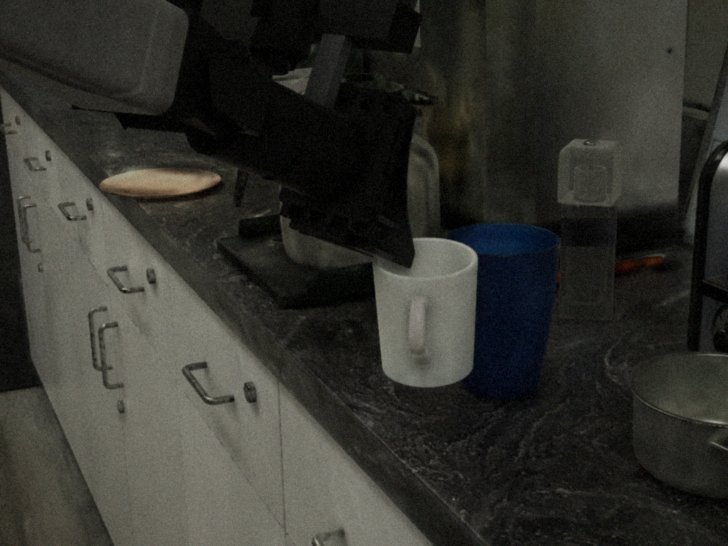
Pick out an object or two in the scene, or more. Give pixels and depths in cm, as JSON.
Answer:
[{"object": "peach oval slab", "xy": [188, 184], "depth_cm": 154.8}, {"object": "white mug", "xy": [434, 325], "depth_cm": 78.7}, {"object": "square salt mill", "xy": [582, 241], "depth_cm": 102.6}]

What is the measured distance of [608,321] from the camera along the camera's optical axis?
1044 millimetres

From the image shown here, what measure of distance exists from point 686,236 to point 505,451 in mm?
532

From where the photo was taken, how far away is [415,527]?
0.82 metres

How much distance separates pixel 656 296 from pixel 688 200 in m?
0.20

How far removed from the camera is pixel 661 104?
119.3 cm

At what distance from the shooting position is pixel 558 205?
117.8 cm

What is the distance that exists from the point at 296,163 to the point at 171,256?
2.184ft

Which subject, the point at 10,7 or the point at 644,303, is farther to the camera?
the point at 644,303

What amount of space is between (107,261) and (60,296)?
590 millimetres

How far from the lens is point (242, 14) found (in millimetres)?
666

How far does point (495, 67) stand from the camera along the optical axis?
1.14 m

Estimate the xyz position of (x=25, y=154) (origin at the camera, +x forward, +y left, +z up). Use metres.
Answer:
(2.531, 0.724, 0.253)

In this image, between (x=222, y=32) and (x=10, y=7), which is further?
(x=222, y=32)

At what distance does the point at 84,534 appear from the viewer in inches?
94.05

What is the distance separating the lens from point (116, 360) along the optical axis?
1.85m

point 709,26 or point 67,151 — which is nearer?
point 709,26

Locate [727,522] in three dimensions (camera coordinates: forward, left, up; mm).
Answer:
(715, -220, -151)
